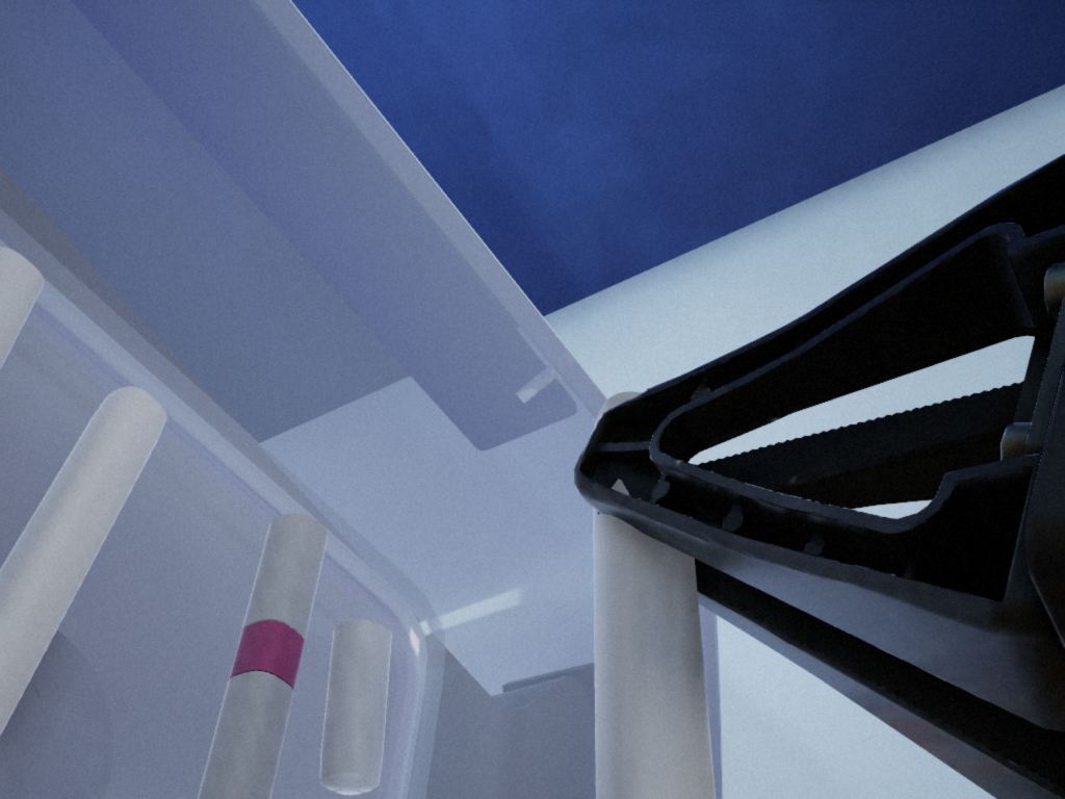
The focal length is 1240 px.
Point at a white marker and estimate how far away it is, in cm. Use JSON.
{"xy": [654, 687], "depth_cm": 14.3}
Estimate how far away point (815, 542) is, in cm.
13.2
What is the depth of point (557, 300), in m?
0.362
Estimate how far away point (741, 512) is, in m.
0.144
